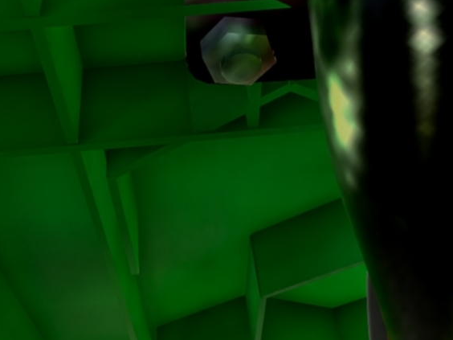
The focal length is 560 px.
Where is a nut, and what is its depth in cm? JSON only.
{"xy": [223, 31], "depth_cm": 10.3}
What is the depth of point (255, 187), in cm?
19.5
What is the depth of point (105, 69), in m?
0.14
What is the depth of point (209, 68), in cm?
10.8
